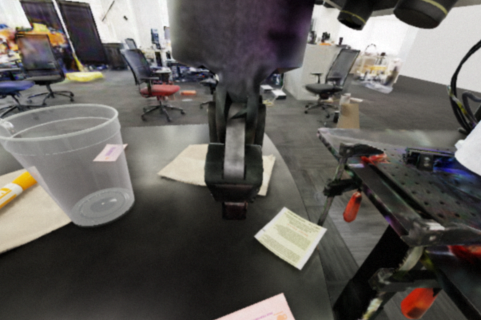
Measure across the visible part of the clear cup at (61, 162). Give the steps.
True size ≈ 12.5 cm
Edge pixels: (50, 107), (73, 222)
Apparent size = √((73 − 50)² + (222 − 107)²) = 117 px
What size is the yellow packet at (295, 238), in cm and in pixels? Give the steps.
True size ≈ 5.6 cm
Edge pixels: (269, 222), (313, 249)
Apparent size = √((313 − 269)² + (249 − 222)²) = 52 px
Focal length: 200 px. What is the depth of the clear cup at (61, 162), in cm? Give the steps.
Depth = focal length × true size / apparent size = 200 × 12.5 / 117 = 21.4 cm
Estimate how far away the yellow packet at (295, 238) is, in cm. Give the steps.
Depth = focal length × true size / apparent size = 200 × 5.6 / 52 = 21.5 cm
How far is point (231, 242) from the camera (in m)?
0.220
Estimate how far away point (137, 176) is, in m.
0.309
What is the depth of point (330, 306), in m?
0.172
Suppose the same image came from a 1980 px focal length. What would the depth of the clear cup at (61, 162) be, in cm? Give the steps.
Depth = focal length × true size / apparent size = 1980 × 12.5 / 117 = 211.5 cm
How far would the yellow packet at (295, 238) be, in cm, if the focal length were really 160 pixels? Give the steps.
Depth = focal length × true size / apparent size = 160 × 5.6 / 52 = 17.2 cm
